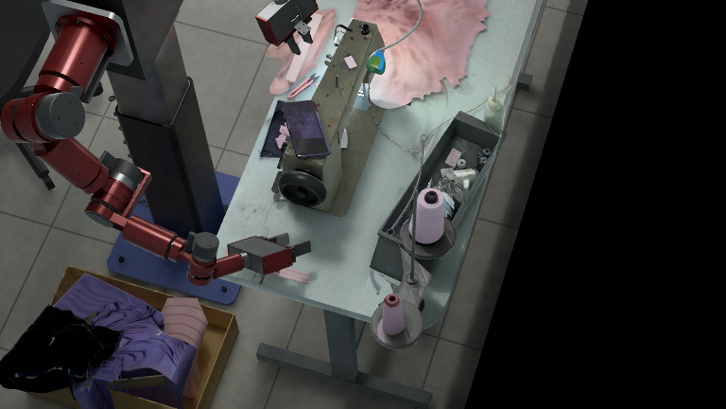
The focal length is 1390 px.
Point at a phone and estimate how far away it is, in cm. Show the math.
Location: (306, 111)
Opposite edges: (289, 134), (322, 124)
Apparent size = √((322 − 289)² + (134 − 124)²) = 34 px
Real size ≈ 8.2 cm
Distance from the camera = focal length × real size / apparent size = 1390 × 8.2 / 34 = 335.2 cm
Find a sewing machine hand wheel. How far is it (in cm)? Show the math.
Location: (311, 186)
Opposite edges: (277, 187), (326, 187)
Apparent size = 326 − 277 = 49 px
Real size ≈ 11.9 cm
Distance from the camera = focal length × real size / apparent size = 1390 × 11.9 / 49 = 337.6 cm
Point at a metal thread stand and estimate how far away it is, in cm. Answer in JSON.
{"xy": [409, 298], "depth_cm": 326.0}
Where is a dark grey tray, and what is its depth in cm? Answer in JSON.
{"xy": [475, 133], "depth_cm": 353.1}
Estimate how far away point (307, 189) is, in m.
3.282
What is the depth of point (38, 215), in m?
4.374
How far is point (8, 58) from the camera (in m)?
4.077
